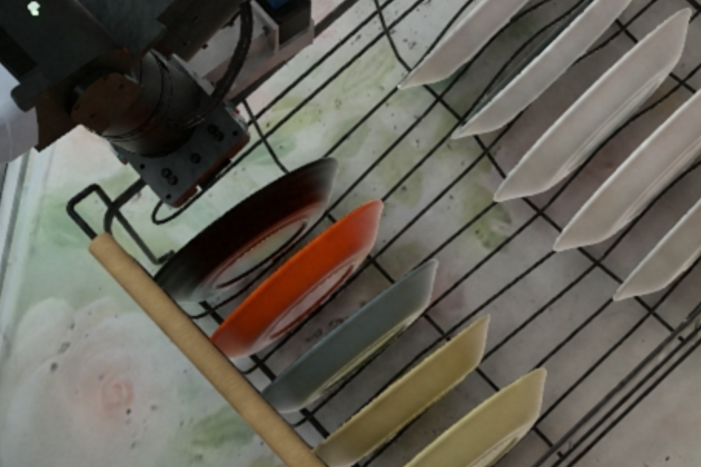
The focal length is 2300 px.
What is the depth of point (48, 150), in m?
1.61
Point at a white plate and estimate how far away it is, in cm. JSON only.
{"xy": [442, 63], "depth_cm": 149.2}
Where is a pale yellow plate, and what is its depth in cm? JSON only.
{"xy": [387, 409], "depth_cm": 138.9}
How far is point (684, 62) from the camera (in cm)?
161.9
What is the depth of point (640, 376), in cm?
154.1
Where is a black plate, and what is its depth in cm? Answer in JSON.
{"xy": [247, 227], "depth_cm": 143.4}
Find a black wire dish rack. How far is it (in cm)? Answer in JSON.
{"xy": [204, 352], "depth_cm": 136.0}
